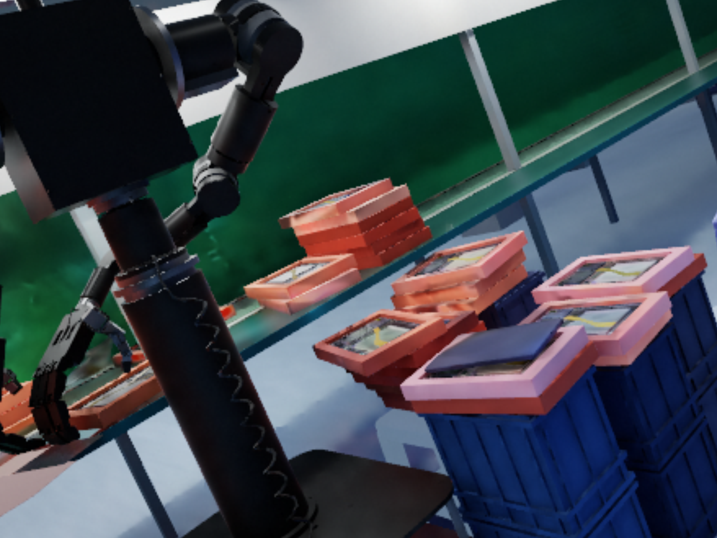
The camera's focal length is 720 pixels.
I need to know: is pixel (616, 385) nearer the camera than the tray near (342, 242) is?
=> yes
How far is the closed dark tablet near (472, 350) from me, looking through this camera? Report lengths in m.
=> 1.48
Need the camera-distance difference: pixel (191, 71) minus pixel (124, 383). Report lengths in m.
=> -0.25
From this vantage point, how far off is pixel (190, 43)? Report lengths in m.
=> 1.45
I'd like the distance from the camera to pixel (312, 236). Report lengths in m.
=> 2.18
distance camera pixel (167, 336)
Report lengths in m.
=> 1.37
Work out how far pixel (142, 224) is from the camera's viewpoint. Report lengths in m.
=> 1.37
